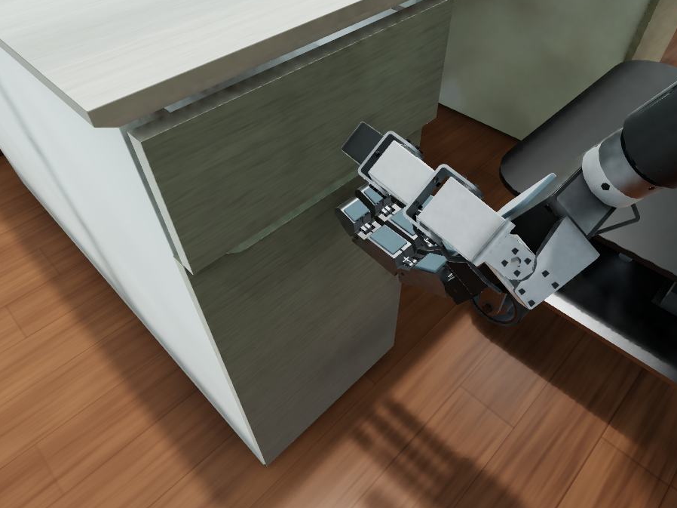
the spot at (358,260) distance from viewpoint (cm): 63.2
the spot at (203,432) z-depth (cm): 87.1
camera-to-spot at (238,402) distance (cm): 61.6
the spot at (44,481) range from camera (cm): 82.1
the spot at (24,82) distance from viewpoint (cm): 47.7
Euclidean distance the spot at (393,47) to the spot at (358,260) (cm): 28.9
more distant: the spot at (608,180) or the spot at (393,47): spot at (393,47)
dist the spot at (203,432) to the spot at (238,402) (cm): 31.3
